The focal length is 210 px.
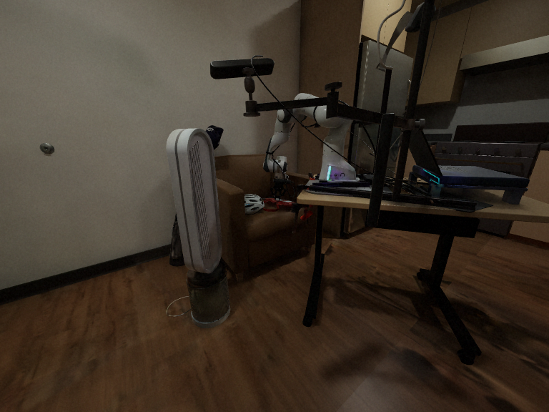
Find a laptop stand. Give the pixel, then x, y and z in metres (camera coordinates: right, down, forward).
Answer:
(512, 194), at (0.942, -0.044, 0.822)

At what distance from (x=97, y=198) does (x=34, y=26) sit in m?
1.00

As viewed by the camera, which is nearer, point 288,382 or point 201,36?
point 288,382

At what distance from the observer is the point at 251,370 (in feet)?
3.09

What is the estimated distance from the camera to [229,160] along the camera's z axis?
1840 millimetres

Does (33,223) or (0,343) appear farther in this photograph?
(33,223)

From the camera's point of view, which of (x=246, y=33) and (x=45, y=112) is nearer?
(x=45, y=112)

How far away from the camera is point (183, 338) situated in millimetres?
1097

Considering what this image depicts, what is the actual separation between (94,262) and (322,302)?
5.569ft

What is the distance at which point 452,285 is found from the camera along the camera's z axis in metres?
1.45

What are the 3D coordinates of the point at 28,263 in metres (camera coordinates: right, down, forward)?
(-1.616, 0.378, 1.365)

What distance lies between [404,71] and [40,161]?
2.91m

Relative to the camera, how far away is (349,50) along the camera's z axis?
1699mm

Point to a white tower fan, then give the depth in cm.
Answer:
(194,222), 94.5 cm

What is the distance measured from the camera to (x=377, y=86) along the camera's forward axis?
1.77m

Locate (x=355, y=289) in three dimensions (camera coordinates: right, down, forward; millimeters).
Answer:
(558, 573, 1432)

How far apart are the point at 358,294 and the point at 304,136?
1.65 m

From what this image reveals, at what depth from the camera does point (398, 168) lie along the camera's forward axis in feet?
2.71

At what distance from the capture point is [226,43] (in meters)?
1.72
